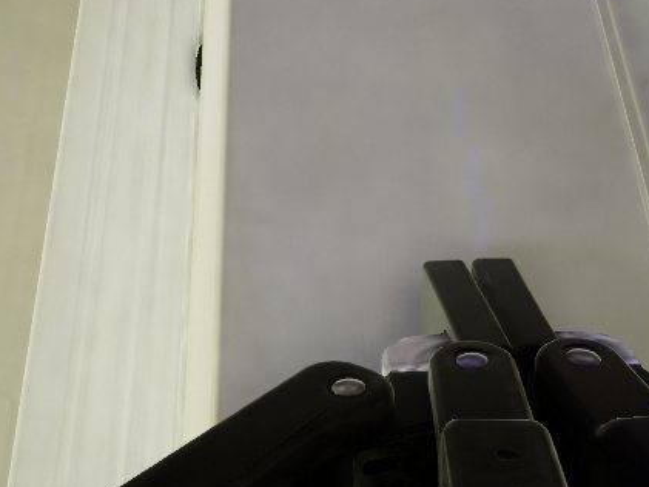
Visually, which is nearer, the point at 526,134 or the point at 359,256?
the point at 359,256

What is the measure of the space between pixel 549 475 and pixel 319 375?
0.04 m

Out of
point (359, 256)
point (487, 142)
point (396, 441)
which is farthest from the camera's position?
point (487, 142)

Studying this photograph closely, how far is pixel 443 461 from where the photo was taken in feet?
0.33

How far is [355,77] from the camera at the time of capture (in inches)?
8.07

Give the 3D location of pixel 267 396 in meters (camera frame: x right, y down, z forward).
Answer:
(-0.007, 0.020, 0.114)

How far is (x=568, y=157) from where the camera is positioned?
212mm

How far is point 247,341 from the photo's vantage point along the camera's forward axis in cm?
16.2

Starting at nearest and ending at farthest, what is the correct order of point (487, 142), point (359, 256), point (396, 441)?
point (396, 441) → point (359, 256) → point (487, 142)

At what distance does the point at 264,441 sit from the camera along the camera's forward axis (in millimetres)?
105

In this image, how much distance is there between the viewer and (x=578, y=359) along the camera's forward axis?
0.12m

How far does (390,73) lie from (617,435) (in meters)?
0.13

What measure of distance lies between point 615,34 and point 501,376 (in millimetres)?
165

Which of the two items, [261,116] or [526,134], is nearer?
[261,116]

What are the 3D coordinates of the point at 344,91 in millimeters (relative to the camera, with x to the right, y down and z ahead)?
(5, -34, 202)

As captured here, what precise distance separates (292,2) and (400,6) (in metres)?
0.03

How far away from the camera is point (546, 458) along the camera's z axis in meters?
0.09

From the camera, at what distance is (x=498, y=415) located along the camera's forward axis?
11.0 cm

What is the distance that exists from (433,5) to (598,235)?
72 millimetres

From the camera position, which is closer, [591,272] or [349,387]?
[349,387]

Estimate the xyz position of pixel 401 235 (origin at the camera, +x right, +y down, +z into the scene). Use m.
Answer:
(0.016, -0.002, 0.185)

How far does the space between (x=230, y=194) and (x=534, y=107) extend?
8.3 cm

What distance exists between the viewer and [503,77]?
22.0 cm
